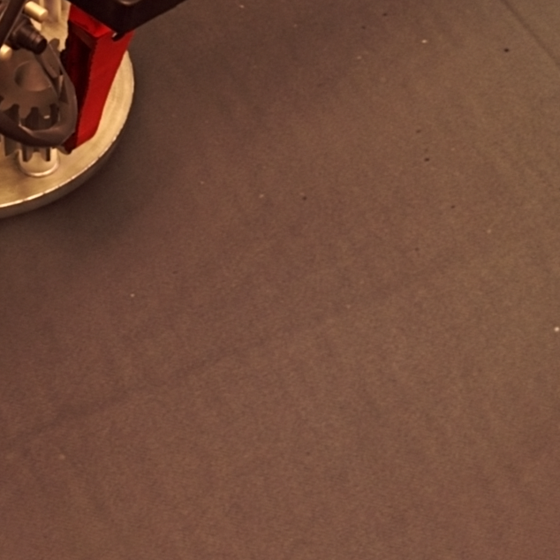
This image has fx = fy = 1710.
Give me the depth of the spot at x=92, y=397. Give it in cm.
61

Distance from the spot at x=129, y=442 to the spot at x=342, y=541, in cm?
8

I want to know how far the spot at x=233, y=132 is from the spot at x=92, y=397. Give it in cm.
14

How distant is the spot at x=130, y=465 from the spot at x=346, y=257, in cm?
13

